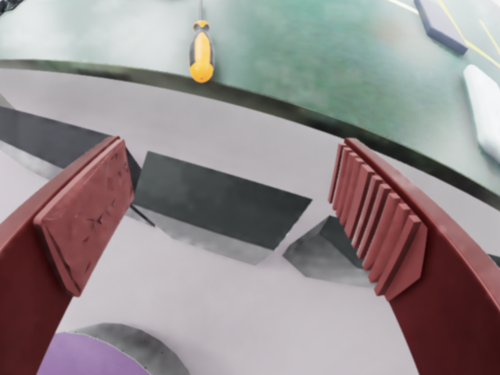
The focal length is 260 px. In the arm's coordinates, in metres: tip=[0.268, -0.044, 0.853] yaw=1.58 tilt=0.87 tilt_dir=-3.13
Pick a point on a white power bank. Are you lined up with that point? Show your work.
White power bank: pixel (480, 88)
Spot straight below the gripper: (231, 274)
Offset right in the image ≈ 0.324 m
Offset up in the image ≈ 0.164 m
Image right, in the arm's axes = (cos(yaw), sin(yaw)) = (cos(1.58), sin(1.58)) = (-0.009, 1.000)
Image up, in the arm's axes = (-sin(yaw), cos(yaw)) = (-1.000, -0.009)
Move = offset right * image right + offset up * image up = 0.324 * (-0.009, 1.000) + 0.164 * (-1.000, -0.009) = (-0.167, 0.323) m
New position = tip + move = (0.268, -0.044) + (-0.167, 0.323) = (0.101, 0.279) m
Length of the move = sqrt((-0.167)^2 + 0.323^2) = 0.364 m
Lined up (within 0.02 m)? 0.364 >= 0.02, so no
